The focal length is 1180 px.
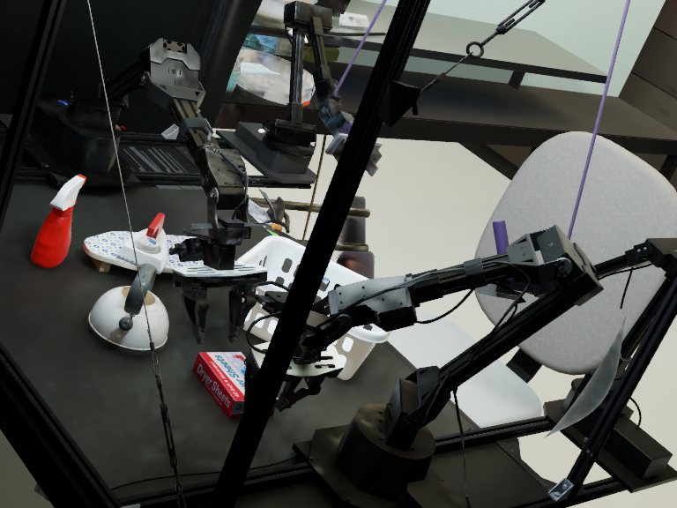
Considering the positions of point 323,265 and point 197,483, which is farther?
point 197,483

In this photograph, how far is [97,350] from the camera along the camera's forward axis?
1.765m

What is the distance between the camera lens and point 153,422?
1.656 meters

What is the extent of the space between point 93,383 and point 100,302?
0.159 m

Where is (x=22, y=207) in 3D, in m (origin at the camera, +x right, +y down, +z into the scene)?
(-0.555, -0.081, 2.078)

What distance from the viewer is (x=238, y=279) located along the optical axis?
5.991ft

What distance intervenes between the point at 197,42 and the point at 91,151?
43.2cm

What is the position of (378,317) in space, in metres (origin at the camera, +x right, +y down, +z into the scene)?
(0.054, 0.085, 1.593)

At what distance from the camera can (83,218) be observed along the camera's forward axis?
83.76 inches

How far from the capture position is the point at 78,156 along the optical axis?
2.214 m

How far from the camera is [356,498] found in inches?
64.34

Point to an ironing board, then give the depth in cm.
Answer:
(107, 242), 200.4 cm

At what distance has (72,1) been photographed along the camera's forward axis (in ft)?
7.667

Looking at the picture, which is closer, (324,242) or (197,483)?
(324,242)

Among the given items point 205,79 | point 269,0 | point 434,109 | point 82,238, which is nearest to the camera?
point 82,238

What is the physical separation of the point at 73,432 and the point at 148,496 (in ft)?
0.521

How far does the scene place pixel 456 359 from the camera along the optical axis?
64.86 inches

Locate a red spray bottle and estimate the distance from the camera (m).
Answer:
(48, 253), 1.908 m

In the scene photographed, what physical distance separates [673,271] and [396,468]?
59.9cm
